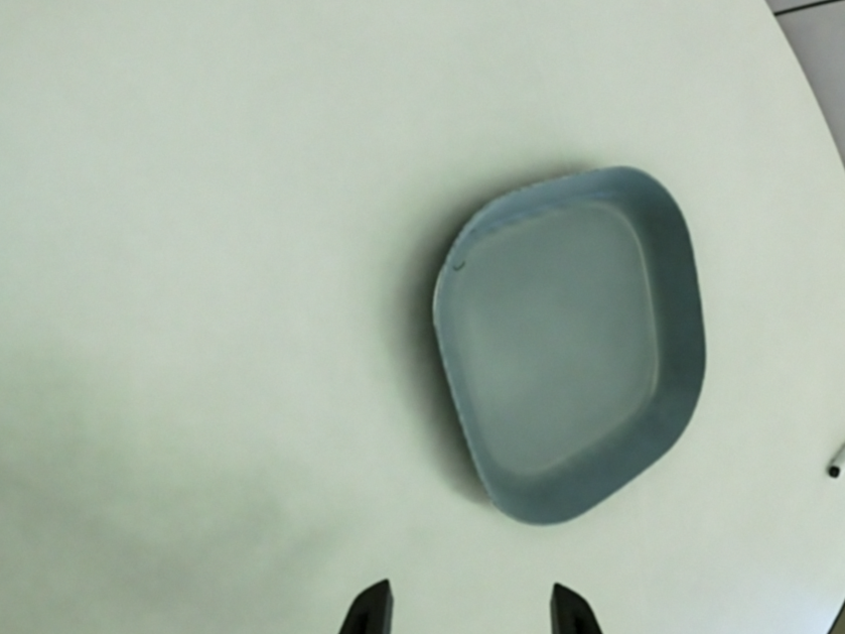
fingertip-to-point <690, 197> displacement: Right: 0.11 m, up: 0.06 m and forward: 0.18 m
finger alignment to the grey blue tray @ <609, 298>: Right: 0.06 m and up: 0.02 m
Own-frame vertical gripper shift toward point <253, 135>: Up
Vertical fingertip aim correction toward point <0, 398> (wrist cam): Up
